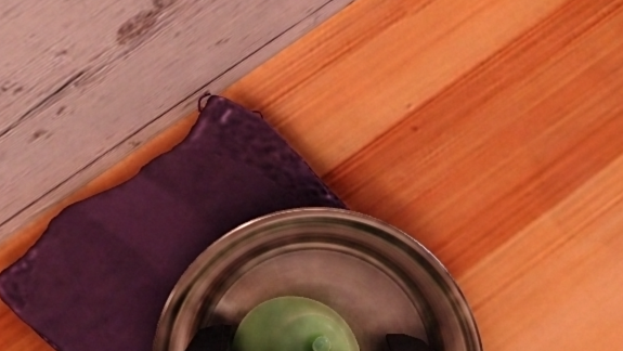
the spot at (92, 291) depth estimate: 21.0 centimeters
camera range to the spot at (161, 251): 21.5 centimeters
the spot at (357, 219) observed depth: 19.0 centimeters
